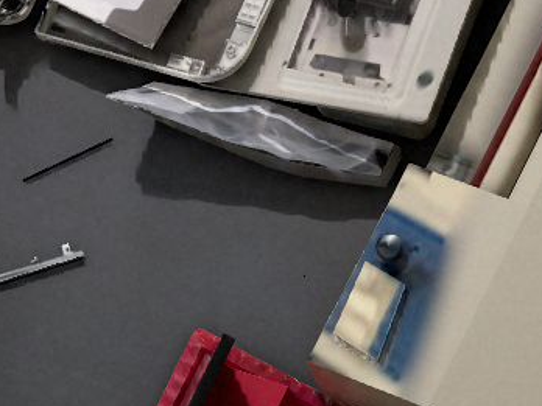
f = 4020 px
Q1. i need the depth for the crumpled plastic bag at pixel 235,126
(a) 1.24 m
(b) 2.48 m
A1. b

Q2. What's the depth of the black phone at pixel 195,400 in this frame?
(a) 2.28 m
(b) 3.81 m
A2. a

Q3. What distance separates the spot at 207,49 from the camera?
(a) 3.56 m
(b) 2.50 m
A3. b

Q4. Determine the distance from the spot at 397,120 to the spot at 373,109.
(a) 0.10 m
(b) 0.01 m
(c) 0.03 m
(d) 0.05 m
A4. c

